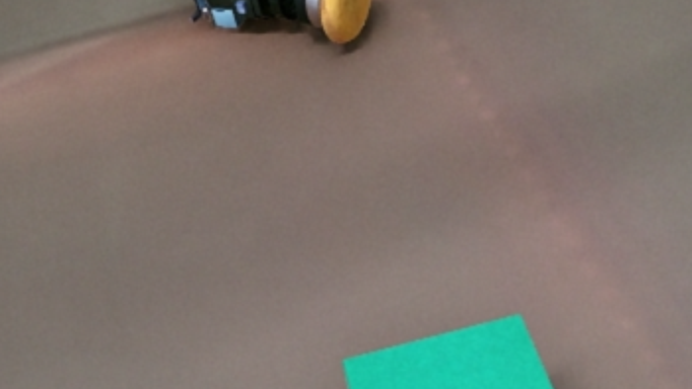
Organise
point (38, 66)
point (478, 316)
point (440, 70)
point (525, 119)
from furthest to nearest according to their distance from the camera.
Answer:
point (38, 66), point (440, 70), point (525, 119), point (478, 316)

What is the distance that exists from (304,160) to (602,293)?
0.405 feet

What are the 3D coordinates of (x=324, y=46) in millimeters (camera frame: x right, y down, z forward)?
(-9, -63, 397)

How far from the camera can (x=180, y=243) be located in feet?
1.09

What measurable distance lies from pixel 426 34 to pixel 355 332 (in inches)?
6.00

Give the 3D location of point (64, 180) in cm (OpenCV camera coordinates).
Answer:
(-10.6, -0.5, 35.9)

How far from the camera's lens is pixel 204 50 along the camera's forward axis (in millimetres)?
402

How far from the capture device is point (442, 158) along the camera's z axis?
347 millimetres

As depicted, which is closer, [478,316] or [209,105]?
[478,316]

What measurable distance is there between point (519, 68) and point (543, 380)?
0.597 ft

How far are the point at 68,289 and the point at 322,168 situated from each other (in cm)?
9.9

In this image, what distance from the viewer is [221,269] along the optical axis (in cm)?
32.3

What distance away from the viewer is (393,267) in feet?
1.04

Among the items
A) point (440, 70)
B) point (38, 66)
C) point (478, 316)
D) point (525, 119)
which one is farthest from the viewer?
point (38, 66)

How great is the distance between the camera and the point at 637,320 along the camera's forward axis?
0.956 feet

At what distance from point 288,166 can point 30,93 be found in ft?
0.39

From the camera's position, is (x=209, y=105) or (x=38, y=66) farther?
(x=38, y=66)

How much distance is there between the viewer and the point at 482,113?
361 mm

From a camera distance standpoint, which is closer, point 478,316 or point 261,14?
point 478,316

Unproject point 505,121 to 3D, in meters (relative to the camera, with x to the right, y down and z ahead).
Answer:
(0.063, -0.029, 0.357)

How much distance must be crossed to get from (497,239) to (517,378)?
0.321 feet

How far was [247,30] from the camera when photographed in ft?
1.34

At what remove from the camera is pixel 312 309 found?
1.011ft
